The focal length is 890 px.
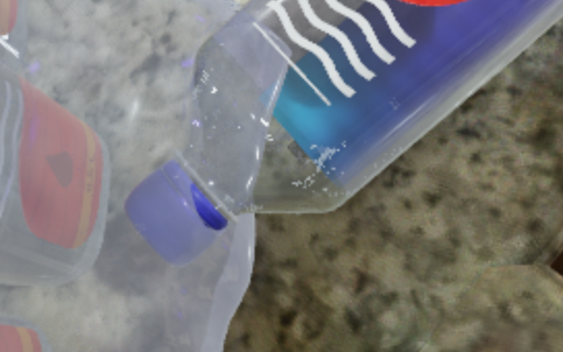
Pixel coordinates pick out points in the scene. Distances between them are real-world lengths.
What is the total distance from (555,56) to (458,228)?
0.228ft

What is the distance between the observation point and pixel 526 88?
31.1 centimetres

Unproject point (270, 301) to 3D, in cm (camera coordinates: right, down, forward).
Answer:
(-0.4, 4.3, 31.0)

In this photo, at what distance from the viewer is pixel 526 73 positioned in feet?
1.024

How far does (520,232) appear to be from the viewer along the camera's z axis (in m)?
0.300

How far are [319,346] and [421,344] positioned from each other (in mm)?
34

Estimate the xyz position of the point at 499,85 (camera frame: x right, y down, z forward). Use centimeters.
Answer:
(7.6, -3.2, 31.3)

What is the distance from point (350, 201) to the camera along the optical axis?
0.313 meters

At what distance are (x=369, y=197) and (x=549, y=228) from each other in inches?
2.39

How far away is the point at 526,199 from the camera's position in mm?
302

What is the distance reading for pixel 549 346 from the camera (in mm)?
290

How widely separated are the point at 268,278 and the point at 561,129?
0.113 metres

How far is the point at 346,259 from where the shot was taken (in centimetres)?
30.8

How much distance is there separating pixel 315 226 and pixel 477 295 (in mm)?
59

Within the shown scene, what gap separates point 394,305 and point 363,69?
0.289ft

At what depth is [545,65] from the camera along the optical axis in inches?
12.26

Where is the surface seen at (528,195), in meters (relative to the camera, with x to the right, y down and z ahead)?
(0.083, 0.006, 0.302)

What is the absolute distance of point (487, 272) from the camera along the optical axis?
29.9 centimetres
